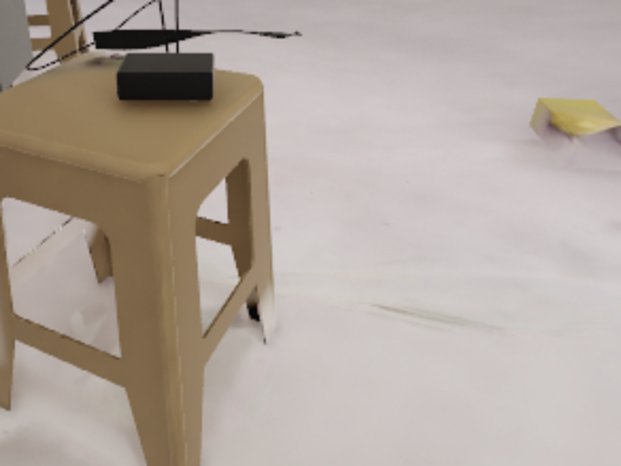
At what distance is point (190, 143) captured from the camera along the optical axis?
542mm

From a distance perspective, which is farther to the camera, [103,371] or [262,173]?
[262,173]

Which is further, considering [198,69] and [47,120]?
[198,69]

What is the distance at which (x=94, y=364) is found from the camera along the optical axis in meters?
0.655

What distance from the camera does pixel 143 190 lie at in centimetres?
50.8

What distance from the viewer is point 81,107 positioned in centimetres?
58.7

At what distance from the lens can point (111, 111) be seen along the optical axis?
58.4 cm

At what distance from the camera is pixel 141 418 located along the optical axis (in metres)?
0.672

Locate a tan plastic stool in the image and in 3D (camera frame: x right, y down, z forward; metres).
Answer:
[122, 188], at (-0.184, -0.042, 0.514)

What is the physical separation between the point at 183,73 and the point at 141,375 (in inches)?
13.83

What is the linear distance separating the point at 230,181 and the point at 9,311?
361mm

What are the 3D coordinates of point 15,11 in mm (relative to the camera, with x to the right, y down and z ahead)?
(-771, -581, 1296)

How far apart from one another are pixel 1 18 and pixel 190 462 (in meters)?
1.123

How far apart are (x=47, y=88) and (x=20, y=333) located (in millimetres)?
321

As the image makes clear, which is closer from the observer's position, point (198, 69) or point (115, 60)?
point (198, 69)

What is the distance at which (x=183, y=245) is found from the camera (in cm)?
57.6

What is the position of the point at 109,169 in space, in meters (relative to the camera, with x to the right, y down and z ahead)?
(-0.193, -0.060, 0.504)

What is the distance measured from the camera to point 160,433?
67.3 centimetres
